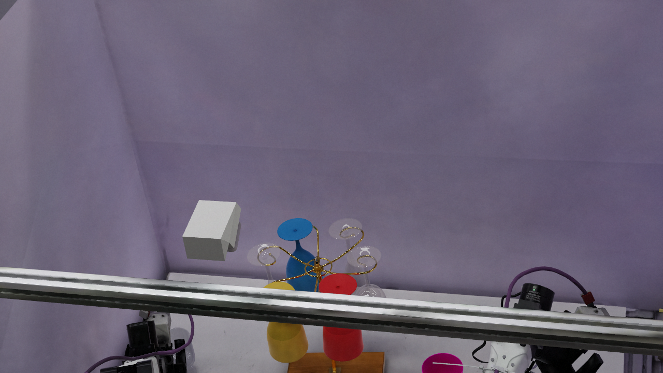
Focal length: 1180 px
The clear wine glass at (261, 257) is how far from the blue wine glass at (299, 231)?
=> 0.3 feet
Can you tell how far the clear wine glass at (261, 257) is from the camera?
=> 8.0 feet
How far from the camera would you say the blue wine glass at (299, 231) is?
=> 8.2 feet
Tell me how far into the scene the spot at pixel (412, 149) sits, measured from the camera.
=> 8.4 feet
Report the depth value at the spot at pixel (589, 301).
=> 6.8 feet
